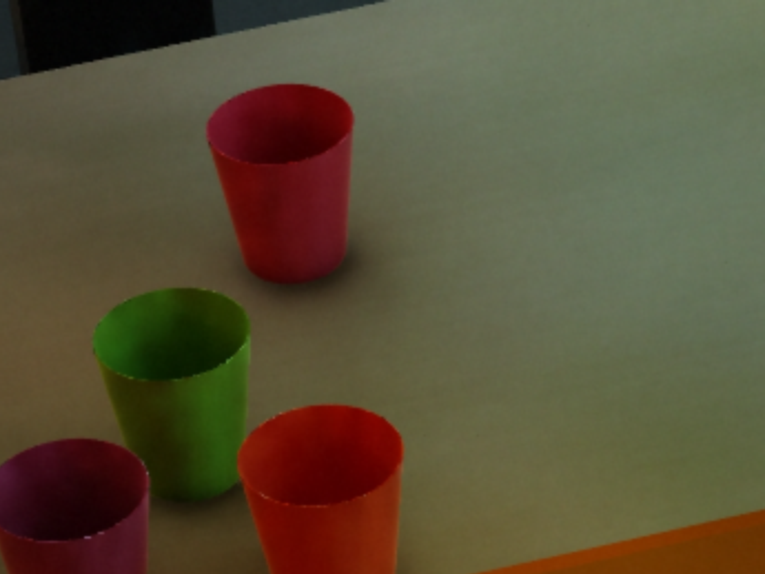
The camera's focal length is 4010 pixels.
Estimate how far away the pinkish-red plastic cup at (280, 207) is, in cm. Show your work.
Physical size ≈ 10.3 cm
Edges: (280, 84), (280, 283)
Size in pixels = 283 - 84 = 199 px
Depth = focal length · physical size / size in pixels = 4010 · 10.3 / 199 = 207.6 cm
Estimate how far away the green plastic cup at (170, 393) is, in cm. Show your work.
Physical size ≈ 10.2 cm
Edges: (170, 288), (170, 500)
Size in pixels = 500 - 288 = 212 px
Depth = focal length · physical size / size in pixels = 4010 · 10.2 / 212 = 192.9 cm
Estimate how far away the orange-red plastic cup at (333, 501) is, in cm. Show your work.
Physical size ≈ 6.9 cm
Edges: (253, 520), (401, 487)
Size in pixels = √((401 - 253)² + (520 - 487)²) = 152 px
Depth = focal length · physical size / size in pixels = 4010 · 6.9 / 152 = 182.0 cm
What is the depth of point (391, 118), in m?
2.187
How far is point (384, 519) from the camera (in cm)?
180.9
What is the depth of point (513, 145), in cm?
215.5
